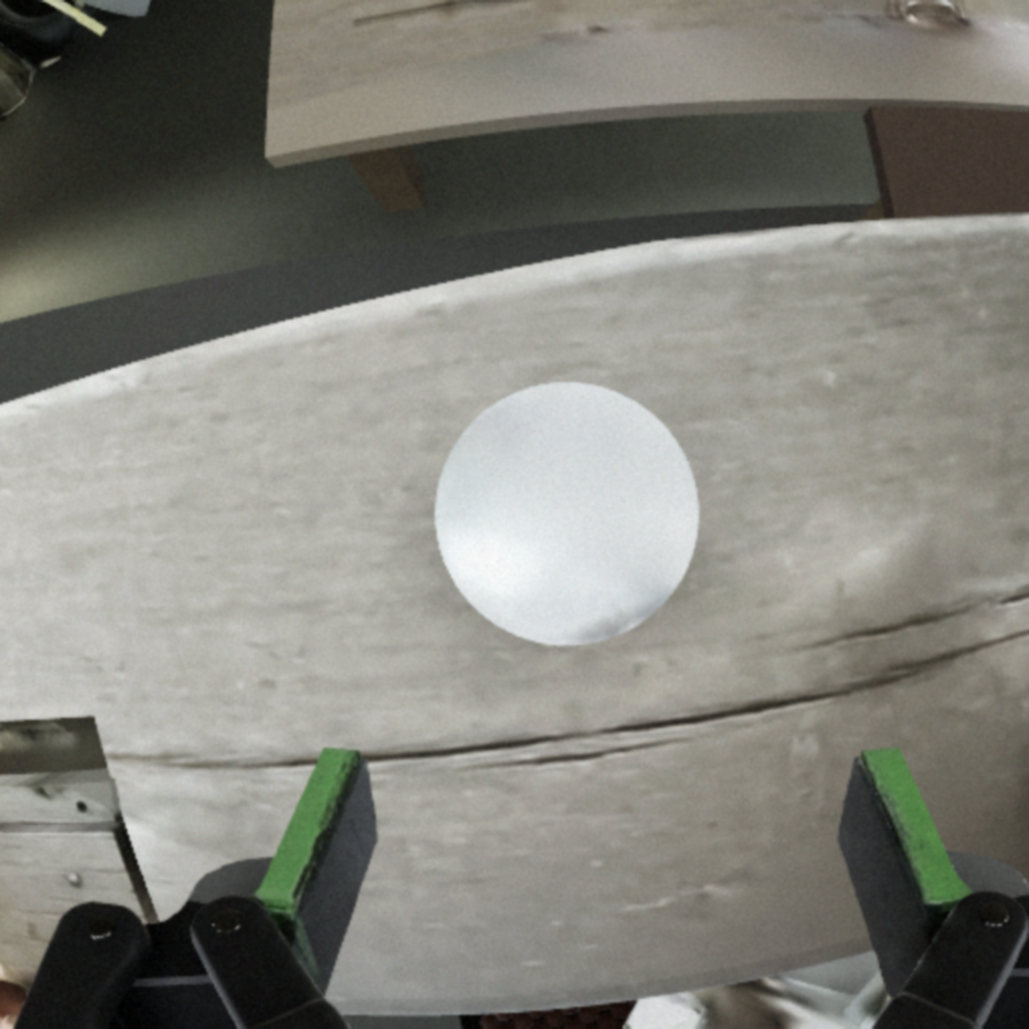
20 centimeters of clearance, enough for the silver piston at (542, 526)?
Yes

